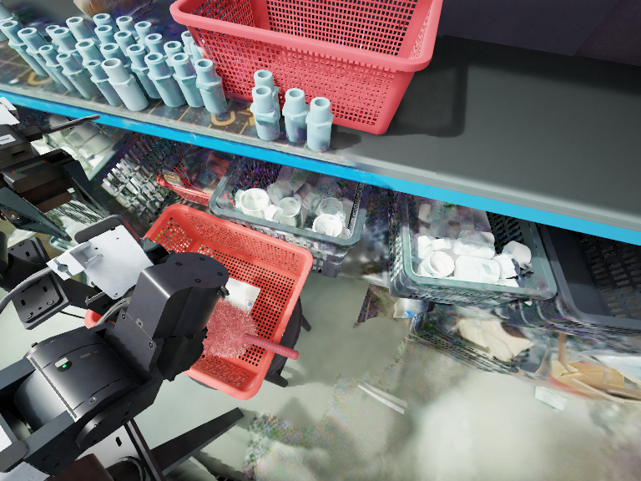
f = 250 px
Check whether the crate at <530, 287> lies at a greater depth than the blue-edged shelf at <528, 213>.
Yep
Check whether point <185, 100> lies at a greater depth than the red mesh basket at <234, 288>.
Nope
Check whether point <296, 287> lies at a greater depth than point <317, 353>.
Nope
